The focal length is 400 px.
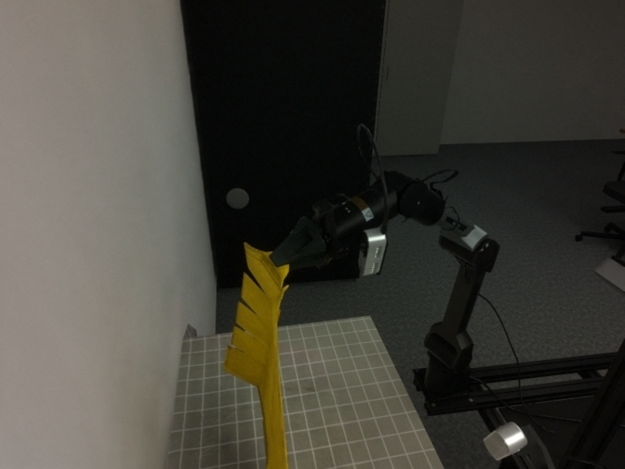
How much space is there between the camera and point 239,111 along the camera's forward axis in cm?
202.8

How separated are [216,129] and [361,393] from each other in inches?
60.32

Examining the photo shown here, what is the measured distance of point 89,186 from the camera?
0.526 m

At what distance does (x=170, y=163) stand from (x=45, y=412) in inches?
35.74

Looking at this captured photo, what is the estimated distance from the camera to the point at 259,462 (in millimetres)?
840

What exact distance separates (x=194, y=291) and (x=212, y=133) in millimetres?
920

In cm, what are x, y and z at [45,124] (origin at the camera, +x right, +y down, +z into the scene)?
(-27.5, -11.3, 41.7)

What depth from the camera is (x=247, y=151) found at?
2.131m

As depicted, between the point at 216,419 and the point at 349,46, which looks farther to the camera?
the point at 349,46

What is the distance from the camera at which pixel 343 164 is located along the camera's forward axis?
2.247 metres

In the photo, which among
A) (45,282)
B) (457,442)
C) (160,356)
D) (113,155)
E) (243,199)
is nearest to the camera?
(45,282)

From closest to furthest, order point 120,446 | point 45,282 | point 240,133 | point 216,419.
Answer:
point 45,282, point 120,446, point 216,419, point 240,133

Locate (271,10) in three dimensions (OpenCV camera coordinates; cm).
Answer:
(-18.6, -101.3, 183.4)

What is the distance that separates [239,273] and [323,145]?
940 mm

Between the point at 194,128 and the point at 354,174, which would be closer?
the point at 194,128

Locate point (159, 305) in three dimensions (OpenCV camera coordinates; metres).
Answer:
(-0.335, 0.156, 0.887)

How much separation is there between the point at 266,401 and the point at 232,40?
1.654m

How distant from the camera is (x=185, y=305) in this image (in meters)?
1.242

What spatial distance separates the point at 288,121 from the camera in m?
2.088

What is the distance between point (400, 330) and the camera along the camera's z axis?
2278 millimetres

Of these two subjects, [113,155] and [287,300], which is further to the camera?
[287,300]

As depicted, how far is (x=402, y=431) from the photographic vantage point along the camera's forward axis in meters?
0.906

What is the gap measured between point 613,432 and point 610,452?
16.52 inches
